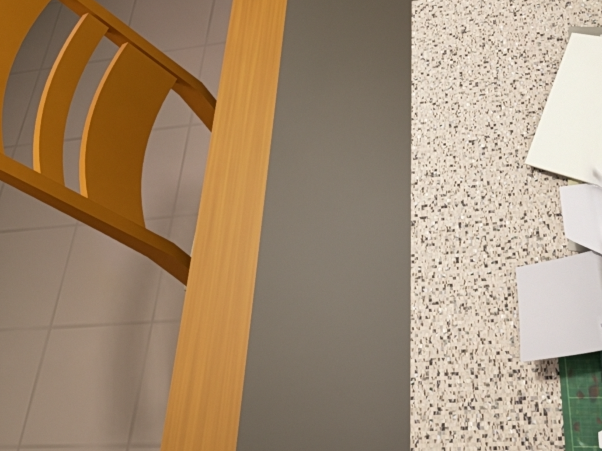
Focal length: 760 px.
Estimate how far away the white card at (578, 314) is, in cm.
87.0
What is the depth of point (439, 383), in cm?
84.0
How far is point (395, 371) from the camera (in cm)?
86.1
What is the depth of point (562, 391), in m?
0.800
